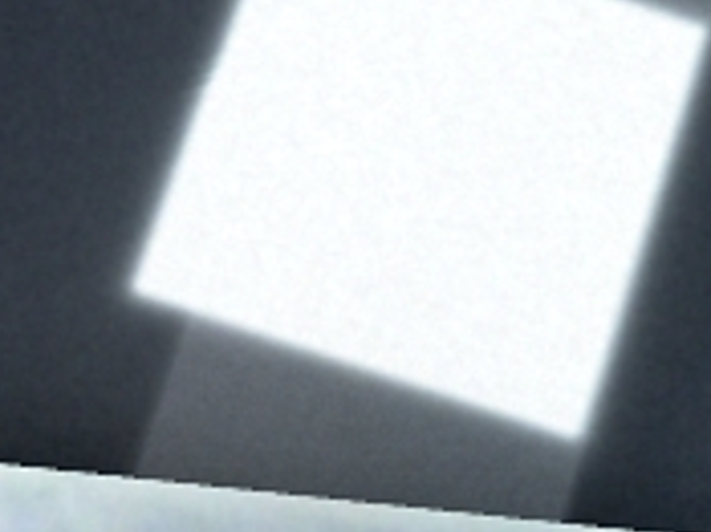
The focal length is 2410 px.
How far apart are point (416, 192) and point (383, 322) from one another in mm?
11

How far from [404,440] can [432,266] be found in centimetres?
1.4

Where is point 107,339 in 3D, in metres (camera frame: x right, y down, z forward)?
(-0.019, 0.006, 0.184)

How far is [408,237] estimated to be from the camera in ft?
0.63

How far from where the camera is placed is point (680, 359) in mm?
195

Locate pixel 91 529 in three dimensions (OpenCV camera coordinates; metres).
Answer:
(-0.018, 0.018, 0.167)

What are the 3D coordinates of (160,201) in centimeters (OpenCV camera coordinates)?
(-1.5, -0.5, 18.7)

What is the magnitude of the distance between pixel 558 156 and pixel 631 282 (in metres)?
0.01

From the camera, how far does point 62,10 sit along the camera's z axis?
18.8 cm

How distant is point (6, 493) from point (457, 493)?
39 mm

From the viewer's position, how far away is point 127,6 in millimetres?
189

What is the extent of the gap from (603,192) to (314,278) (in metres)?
0.03

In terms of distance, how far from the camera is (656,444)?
0.19 m

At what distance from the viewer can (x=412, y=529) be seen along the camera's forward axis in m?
0.17

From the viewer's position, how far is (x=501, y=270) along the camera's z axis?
193mm

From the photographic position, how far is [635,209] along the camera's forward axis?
0.645ft

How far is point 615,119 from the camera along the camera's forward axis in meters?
0.20
